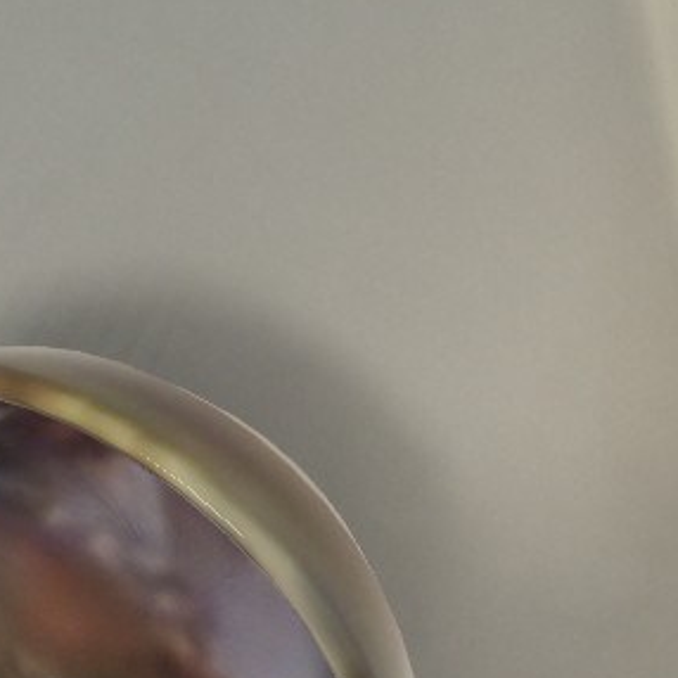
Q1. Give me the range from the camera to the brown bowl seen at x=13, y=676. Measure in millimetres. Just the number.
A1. 156

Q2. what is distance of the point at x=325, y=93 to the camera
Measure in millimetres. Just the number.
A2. 121

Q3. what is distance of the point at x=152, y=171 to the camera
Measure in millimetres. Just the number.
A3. 133

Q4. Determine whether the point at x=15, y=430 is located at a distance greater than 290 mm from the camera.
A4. No

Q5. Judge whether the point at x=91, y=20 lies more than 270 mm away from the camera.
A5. No

